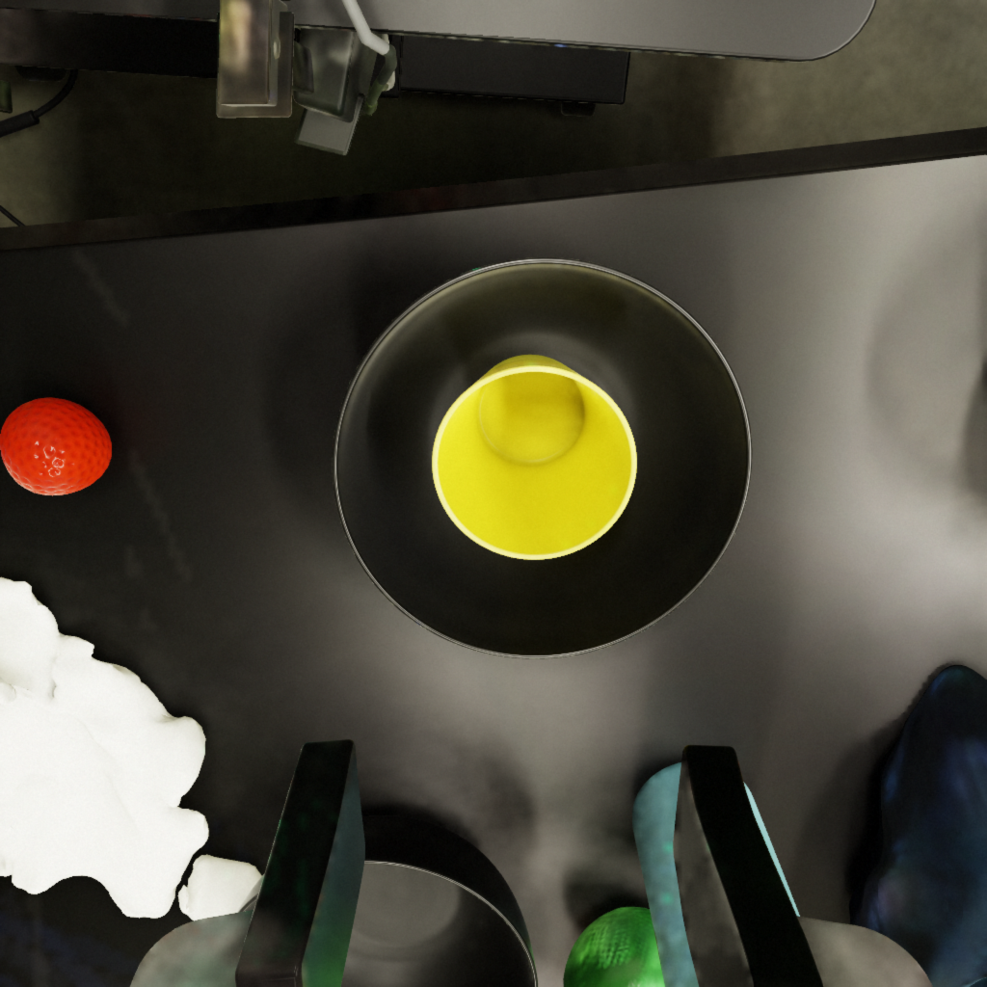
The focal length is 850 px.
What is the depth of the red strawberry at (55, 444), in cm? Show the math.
Actual span ~ 4.4 cm
Edge pixels: (55, 398), (55, 495)
Span in pixels = 495 - 398 = 97 px
Distance = focal length * actual span / span in pixels = 850 * 4.4 / 97 = 38.6 cm
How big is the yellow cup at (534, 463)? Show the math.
Actual span ~ 7.9 cm
Edge pixels: (463, 392), (604, 533)
Span in pixels = sqrt((604 - 463)**2 + (533 - 392)**2) = 199 px
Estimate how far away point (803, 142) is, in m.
1.038
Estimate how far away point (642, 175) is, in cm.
38.7
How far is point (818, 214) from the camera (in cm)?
37.8
